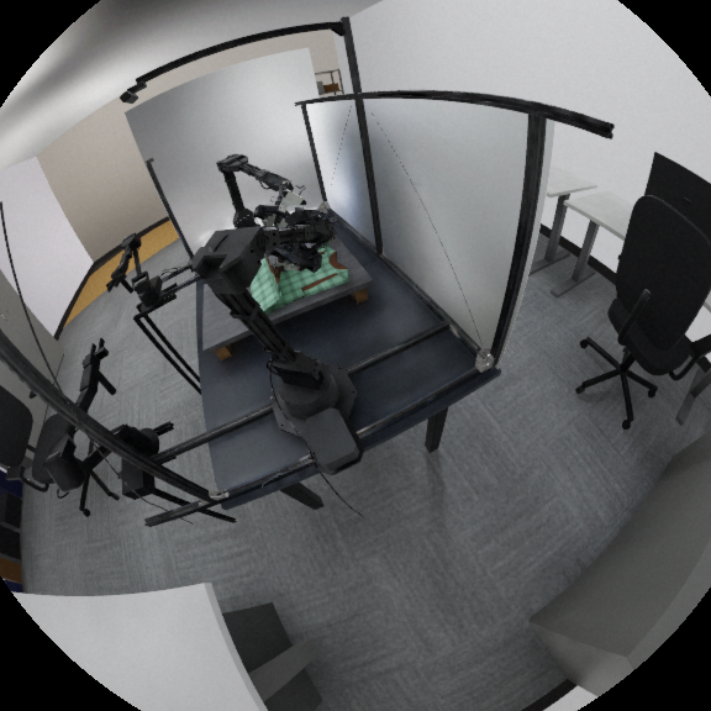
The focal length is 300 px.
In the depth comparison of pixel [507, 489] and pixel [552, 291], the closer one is pixel [507, 489].
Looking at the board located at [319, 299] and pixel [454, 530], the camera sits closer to the board located at [319, 299].
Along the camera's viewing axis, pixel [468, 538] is 40.9 inches out.
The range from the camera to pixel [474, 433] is 52.6 inches.
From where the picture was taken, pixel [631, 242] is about 30.4 inches away.
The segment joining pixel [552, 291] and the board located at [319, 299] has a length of 72.3 inches.
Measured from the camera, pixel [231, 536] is 46.4 inches away.
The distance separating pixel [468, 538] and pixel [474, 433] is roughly 20.2 inches.
